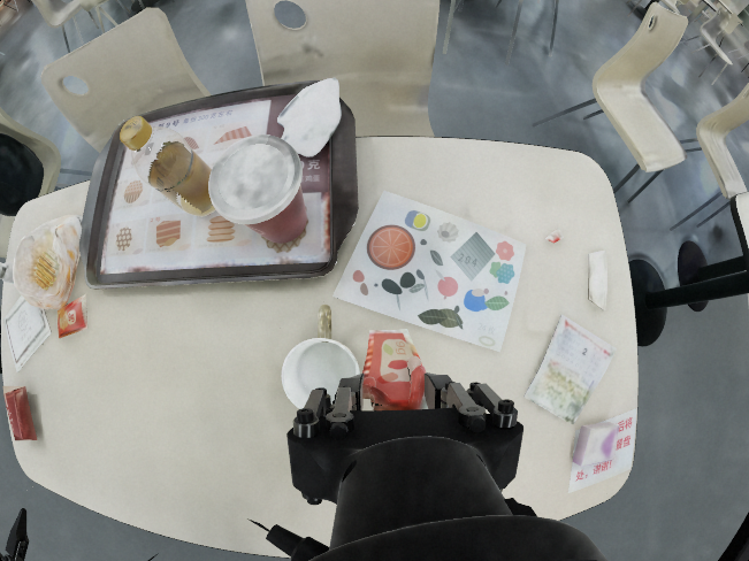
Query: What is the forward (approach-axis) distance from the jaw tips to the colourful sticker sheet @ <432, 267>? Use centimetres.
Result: Roughly 16.0cm ahead of the tips.
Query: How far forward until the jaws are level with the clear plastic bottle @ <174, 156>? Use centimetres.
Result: Roughly 2.8cm.
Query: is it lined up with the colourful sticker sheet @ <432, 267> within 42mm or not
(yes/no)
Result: No
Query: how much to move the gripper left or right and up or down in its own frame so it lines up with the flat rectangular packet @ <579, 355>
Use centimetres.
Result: It's 26.9cm to the right and 3.4cm down in the gripper's frame.
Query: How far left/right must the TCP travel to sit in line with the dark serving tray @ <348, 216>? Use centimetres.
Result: 4.4cm to the left, more or less.
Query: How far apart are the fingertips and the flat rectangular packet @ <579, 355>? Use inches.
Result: My estimate: 12.1in.
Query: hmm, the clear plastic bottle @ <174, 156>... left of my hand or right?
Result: From what I can see, left.
